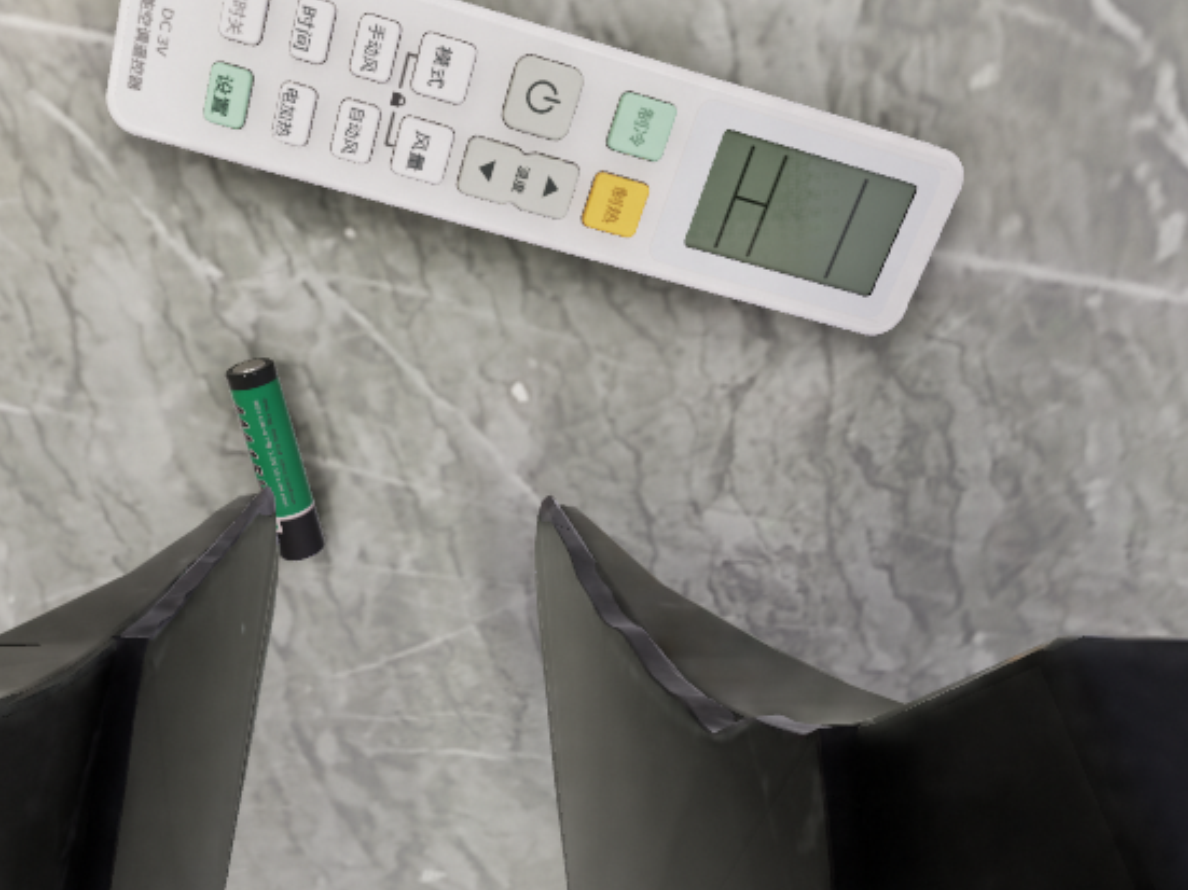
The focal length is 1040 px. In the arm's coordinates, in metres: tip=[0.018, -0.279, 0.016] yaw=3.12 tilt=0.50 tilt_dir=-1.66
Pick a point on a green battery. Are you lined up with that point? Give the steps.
Green battery: pixel (272, 466)
Where the gripper would land: (402, 326)
Offset right in the picture ≈ -0.026 m
Offset up in the picture ≈ -0.027 m
Picture right, in the arm's axes = (cos(yaw), sin(yaw)) = (cos(3.12), sin(3.12)) = (-1.000, 0.022)
Picture up, in the arm's axes = (-sin(yaw), cos(yaw)) = (-0.022, -1.000)
Move = offset right * picture right + offset up * picture up = -0.026 * (-1.000, 0.022) + (-0.027) * (-0.022, -1.000) = (0.027, 0.026) m
Goal = tip + move = (0.018, -0.279) + (0.027, 0.026) = (0.045, -0.253) m
Length of the move = sqrt(0.027^2 + 0.026^2) = 0.037 m
Lined up (within 0.02 m)? 0.037 >= 0.02, so no
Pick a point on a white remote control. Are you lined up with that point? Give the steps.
White remote control: pixel (404, 61)
Where the gripper would land: (402, 326)
Offset right in the picture ≈ 0.001 m
Offset up in the picture ≈ 0.052 m
Picture right, in the arm's axes = (cos(yaw), sin(yaw)) = (cos(3.12), sin(3.12)) = (-1.000, 0.022)
Picture up, in the arm's axes = (-sin(yaw), cos(yaw)) = (-0.022, -1.000)
Move = offset right * picture right + offset up * picture up = 0.001 * (-1.000, 0.022) + 0.052 * (-0.022, -1.000) = (-0.002, -0.052) m
Goal = tip + move = (0.018, -0.279) + (-0.002, -0.052) = (0.016, -0.331) m
Length of the move = sqrt((-0.002)^2 + (-0.052)^2) = 0.052 m
Lined up (within 0.02 m)? 0.052 >= 0.02, so no
